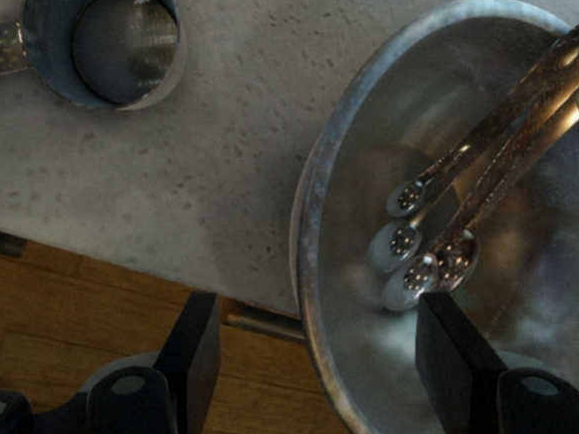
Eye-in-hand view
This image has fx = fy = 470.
1. Please give the horizontal and the vertical move that line up the jaws with the metal utensil @ 83,33. Measure in meters.
left: 0.089, up: 0.082
2. Please give the horizontal and the vertical move that line up the jaws with the point at 351,191. Measure in meters.
right: 0.024, up: 0.011
3. In this image, how far are the gripper's fingertips from the point at 442,279? Measure in meters.
0.131
4. left/right distance from the fingertips to the point at 504,258
Measure in meters.
right: 0.116
5. Along the approach axis only, how far from the fingertips to the metal utensil @ 83,33? Measure in meters.
0.084
6. what's the forward distance to the point at 504,258 from the fingertips along the tool axis
Measure in meters.
0.146
